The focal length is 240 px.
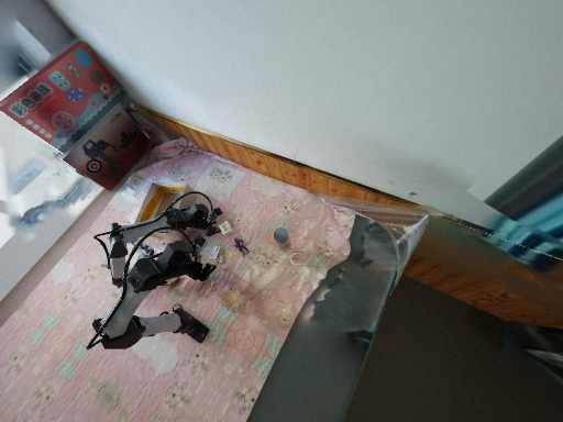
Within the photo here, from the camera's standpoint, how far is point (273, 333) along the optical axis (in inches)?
41.73

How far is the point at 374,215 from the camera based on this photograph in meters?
1.174

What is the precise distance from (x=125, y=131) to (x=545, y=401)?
2.859m

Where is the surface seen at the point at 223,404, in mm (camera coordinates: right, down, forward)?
(-233, 782, 975)

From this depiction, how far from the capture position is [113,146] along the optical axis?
1505 millimetres

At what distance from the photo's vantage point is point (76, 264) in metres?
1.383

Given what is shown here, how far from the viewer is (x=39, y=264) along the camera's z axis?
1442 millimetres

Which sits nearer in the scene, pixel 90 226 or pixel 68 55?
pixel 68 55

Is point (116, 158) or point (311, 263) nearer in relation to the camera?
point (311, 263)

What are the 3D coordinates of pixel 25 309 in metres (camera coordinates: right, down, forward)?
(-1.377, 0.530, 1.304)

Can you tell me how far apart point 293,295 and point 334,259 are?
25.6 cm

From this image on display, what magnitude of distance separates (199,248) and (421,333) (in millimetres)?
1491

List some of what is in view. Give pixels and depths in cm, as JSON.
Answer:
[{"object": "pink quilt", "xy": [337, 225], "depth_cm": 122.6}, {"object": "clear plastic sheet", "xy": [407, 233], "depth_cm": 106.4}]

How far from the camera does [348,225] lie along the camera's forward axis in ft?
3.974

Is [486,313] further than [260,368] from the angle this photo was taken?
Yes

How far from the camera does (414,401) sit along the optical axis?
1384mm

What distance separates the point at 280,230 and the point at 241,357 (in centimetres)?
57.3

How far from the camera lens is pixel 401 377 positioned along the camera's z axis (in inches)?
56.73
